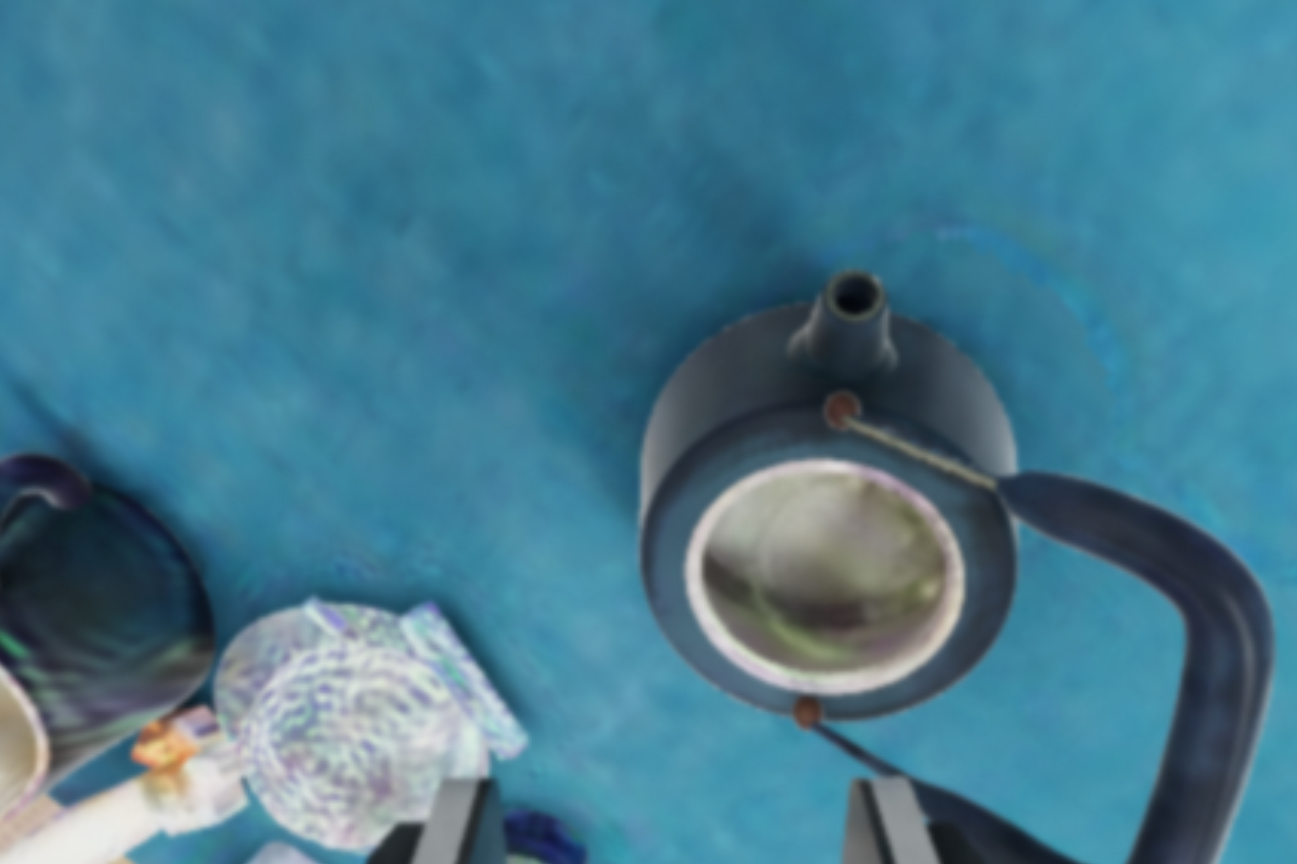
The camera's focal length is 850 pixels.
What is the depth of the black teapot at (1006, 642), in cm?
15.7
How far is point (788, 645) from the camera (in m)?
0.23
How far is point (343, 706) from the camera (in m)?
0.26
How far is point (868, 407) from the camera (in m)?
0.17
